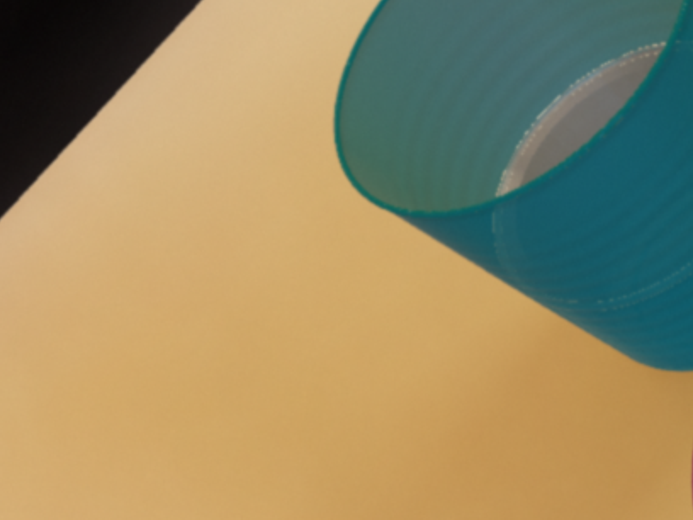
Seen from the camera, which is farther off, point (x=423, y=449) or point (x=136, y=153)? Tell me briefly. Comparing point (x=136, y=153) and point (x=423, y=449), the more distant object is point (x=136, y=153).
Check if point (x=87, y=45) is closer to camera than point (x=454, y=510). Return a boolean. False
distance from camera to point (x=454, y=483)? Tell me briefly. The depth of point (x=454, y=483) is 0.358 m.
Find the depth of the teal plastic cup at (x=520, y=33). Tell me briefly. The teal plastic cup at (x=520, y=33) is at a depth of 0.334 m.
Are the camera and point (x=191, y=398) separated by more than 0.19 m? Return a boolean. True
